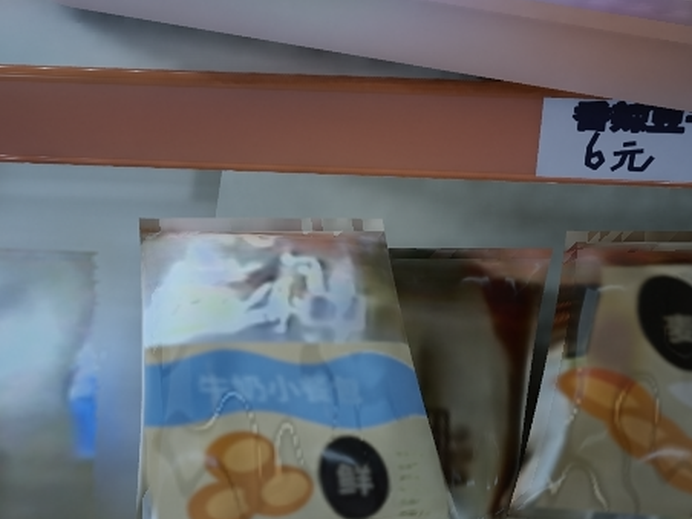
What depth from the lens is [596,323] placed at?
767mm

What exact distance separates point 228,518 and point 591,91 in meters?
0.443

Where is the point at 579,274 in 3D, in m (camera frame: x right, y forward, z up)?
(0.187, 0.802, -0.012)

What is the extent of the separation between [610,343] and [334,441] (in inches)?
8.77

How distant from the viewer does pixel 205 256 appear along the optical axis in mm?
748

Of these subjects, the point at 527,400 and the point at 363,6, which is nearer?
the point at 363,6

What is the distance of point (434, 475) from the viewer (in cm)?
74.2

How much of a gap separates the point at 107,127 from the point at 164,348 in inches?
12.62

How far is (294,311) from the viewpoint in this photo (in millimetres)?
714

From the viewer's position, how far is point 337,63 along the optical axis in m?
0.420

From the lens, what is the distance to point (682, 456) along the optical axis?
2.364ft

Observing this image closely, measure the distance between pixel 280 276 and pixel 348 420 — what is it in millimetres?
113

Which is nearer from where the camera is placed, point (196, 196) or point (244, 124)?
point (244, 124)

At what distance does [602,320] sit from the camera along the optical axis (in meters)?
0.765

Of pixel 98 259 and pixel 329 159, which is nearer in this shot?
pixel 329 159

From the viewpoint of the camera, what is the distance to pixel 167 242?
77.9cm

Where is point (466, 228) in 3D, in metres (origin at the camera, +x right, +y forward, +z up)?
(0.110, 0.923, 0.028)
